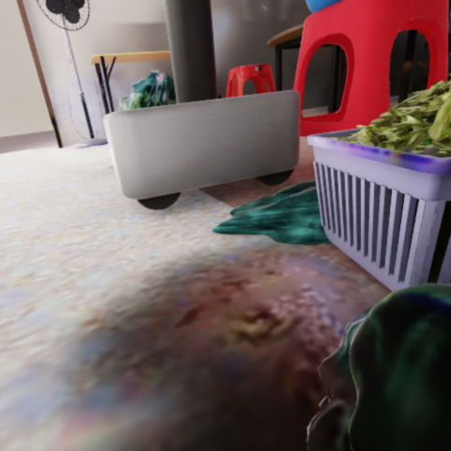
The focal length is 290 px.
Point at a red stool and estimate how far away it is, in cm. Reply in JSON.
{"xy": [239, 77], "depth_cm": 208.0}
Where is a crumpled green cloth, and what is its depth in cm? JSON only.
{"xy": [294, 225], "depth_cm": 56.4}
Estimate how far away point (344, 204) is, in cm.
44.1
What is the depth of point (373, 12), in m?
0.678
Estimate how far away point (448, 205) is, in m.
0.310
